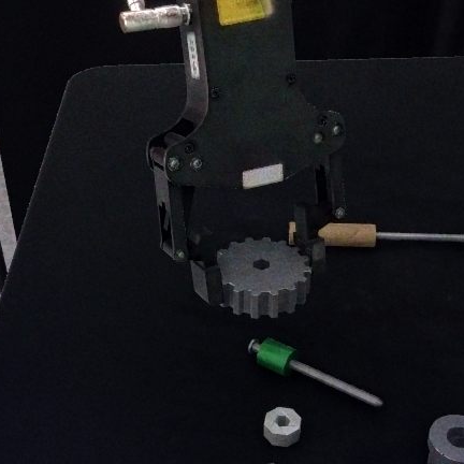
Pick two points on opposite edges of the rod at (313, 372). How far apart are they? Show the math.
Physical size ~ 10.1 cm
Opposite edges: (249, 344), (382, 403)
Size in pixels = sqrt((382 - 249)**2 + (403 - 344)**2) = 145 px
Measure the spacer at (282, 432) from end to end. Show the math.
Physical size ~ 2.5 cm
Opposite edges: (282, 407), (282, 446)
Size in pixels = 446 - 407 = 39 px
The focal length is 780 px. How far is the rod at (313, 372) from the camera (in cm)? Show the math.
Distance = focal length * physical size / size in pixels = 780 * 10.1 / 145 = 54.3 cm
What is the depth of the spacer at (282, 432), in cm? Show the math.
Distance = focal length * physical size / size in pixels = 780 * 2.5 / 39 = 50.0 cm
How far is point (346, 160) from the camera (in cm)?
78.4
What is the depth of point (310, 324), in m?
0.58
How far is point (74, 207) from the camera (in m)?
0.71
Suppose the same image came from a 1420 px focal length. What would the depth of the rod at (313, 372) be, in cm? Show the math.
Distance = focal length * physical size / size in pixels = 1420 * 10.1 / 145 = 98.9 cm
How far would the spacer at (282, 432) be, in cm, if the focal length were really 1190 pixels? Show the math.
Distance = focal length * physical size / size in pixels = 1190 * 2.5 / 39 = 76.3 cm
